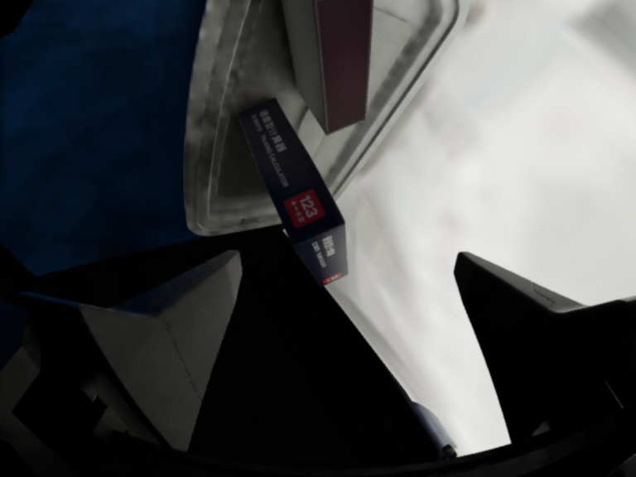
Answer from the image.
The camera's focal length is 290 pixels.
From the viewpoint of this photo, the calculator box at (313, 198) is 20 cm away.
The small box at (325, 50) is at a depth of 15 cm.
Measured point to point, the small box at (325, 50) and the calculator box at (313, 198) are 10 cm apart.
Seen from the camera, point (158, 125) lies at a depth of 21 cm.
